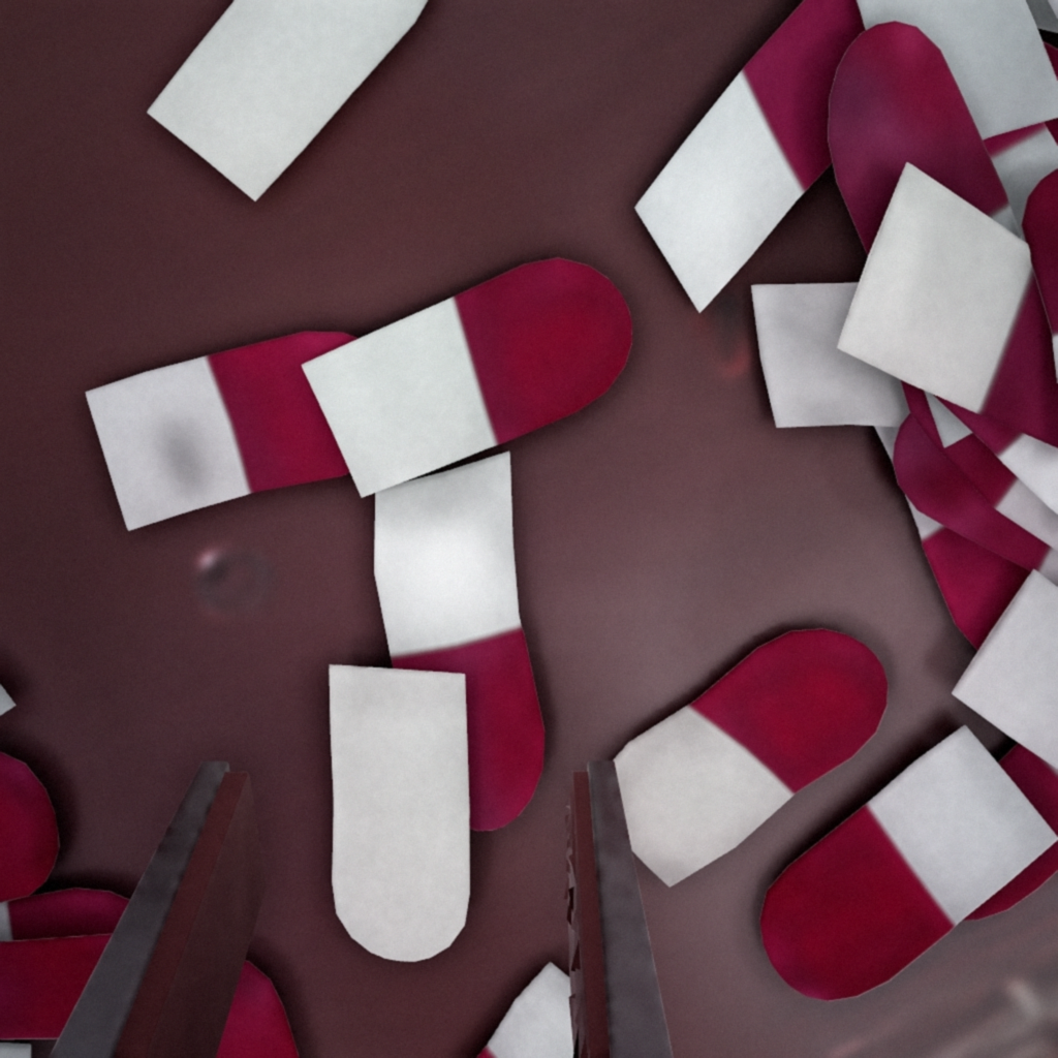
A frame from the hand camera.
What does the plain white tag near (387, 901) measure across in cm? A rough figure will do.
2 cm
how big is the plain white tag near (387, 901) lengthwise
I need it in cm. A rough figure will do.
5 cm
